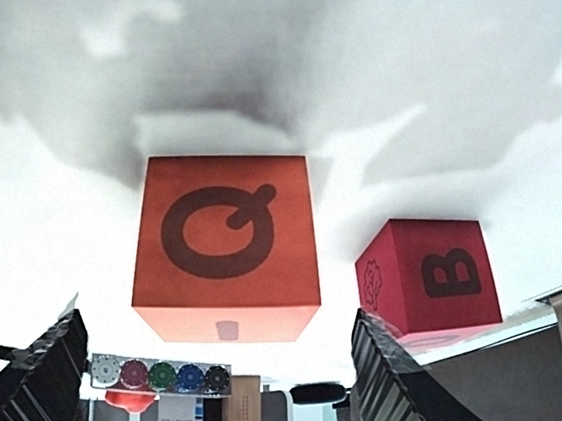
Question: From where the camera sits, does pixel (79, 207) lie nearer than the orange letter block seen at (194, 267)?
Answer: No.

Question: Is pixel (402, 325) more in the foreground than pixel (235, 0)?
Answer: No.

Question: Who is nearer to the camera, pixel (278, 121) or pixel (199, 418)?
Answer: pixel (278, 121)

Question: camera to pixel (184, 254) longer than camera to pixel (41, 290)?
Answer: No.

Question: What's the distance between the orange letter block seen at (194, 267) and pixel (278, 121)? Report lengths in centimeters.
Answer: 4.7

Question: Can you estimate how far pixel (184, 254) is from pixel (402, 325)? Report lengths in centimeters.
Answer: 9.2

